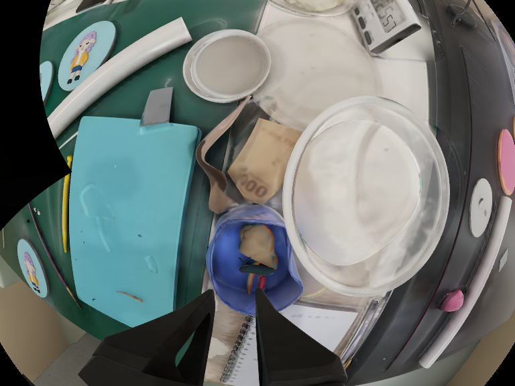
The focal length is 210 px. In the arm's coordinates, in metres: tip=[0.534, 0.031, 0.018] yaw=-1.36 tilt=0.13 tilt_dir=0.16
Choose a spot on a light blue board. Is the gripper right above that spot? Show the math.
Light blue board: at (123, 178)
Where the gripper would land: (240, 263)
Gap right in the image ≈ -0.096 m
Gap up in the image ≈ 0.071 m
Image right, in the arm's axes = (cos(yaw), sin(yaw)) = (cos(-1.36), sin(-1.36)) = (0.209, -0.978)
Image up, in the arm's axes = (-sin(yaw), cos(yaw)) = (0.978, 0.209)
Move = gap right × image right + gap up × image up = -0.096 × (0.209, -0.978) + 0.071 × (0.978, 0.209) = (0.049, 0.109) m
New position = tip + move = (0.534, 0.031) + (0.049, 0.109) = (0.583, 0.140) m
Length of the move = √(0.049² + 0.109²) = 0.120 m
Lined up (within 0.02 m)? 0.120 ≥ 0.02, so no
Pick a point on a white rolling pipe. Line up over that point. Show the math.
White rolling pipe: at (151, 51)
Where the gripper would land: (240, 263)
Gap right in the image ≈ -0.075 m
Gap up in the image ≈ 0.178 m
Image right, in the arm's axes = (cos(yaw), sin(yaw)) = (cos(-1.36), sin(-1.36)) = (0.209, -0.978)
Image up, in the arm's axes = (-sin(yaw), cos(yaw)) = (0.978, 0.209)
Move = gap right × image right + gap up × image up = -0.075 × (0.209, -0.978) + 0.178 × (0.978, 0.209) = (0.158, 0.111) m
New position = tip + move = (0.534, 0.031) + (0.158, 0.111) = (0.692, 0.142) m
Length of the move = √(0.158² + 0.111²) = 0.193 m
Lined up to begin with (within 0.02 m)? 0.193 ≥ 0.02, so no
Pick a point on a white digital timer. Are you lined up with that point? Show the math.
White digital timer: at (393, 27)
Where the gripper would land: (240, 263)
Gap right in the image ≈ 0.125 m
Gap up in the image ≈ 0.199 m
Image right, in the arm's axes = (cos(yaw), sin(yaw)) = (cos(-1.36), sin(-1.36)) = (0.209, -0.978)
Image up, in the arm's axes = (-sin(yaw), cos(yaw)) = (0.978, 0.209)
Move = gap right × image right + gap up × image up = 0.125 × (0.209, -0.978) + 0.199 × (0.978, 0.209) = (0.221, -0.081) m
New position = tip + move = (0.534, 0.031) + (0.221, -0.081) = (0.755, -0.050) m
Length of the move = √(0.221² + (-0.081)²) = 0.235 m
Lined up (within 0.02 m)? 0.235 ≥ 0.02, so no
